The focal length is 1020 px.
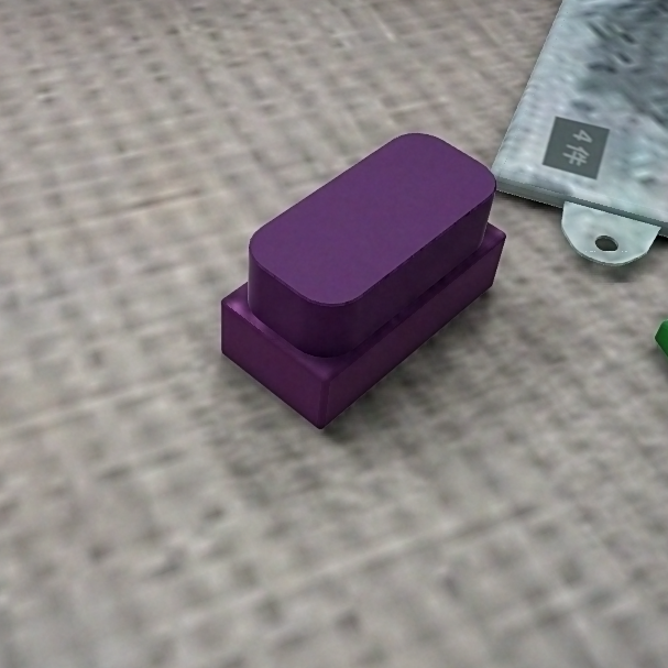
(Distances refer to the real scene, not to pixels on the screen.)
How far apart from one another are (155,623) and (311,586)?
0.102ft

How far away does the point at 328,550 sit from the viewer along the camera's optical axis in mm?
204

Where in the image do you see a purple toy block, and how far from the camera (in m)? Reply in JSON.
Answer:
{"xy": [315, 330], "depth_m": 0.207}

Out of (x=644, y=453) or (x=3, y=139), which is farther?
(x=3, y=139)

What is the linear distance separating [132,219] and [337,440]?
0.085m

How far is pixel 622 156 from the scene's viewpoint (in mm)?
285

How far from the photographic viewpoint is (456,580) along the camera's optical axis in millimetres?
202

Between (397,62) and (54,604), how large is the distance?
20.0 cm

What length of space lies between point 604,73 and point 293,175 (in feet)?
0.342

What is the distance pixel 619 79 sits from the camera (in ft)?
1.014

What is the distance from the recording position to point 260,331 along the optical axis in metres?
0.217

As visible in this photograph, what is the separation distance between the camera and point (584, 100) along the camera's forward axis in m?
0.301

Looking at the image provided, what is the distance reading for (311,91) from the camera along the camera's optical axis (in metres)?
0.306

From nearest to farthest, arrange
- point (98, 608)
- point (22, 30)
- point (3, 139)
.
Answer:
point (98, 608) < point (3, 139) < point (22, 30)

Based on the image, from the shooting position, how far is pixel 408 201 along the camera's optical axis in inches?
8.79

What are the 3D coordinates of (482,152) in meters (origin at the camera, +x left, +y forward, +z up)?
(-0.043, 0.293, 0.052)

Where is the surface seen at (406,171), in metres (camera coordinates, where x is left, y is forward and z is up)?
(-0.016, 0.230, 0.037)

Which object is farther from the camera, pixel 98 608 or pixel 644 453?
pixel 644 453
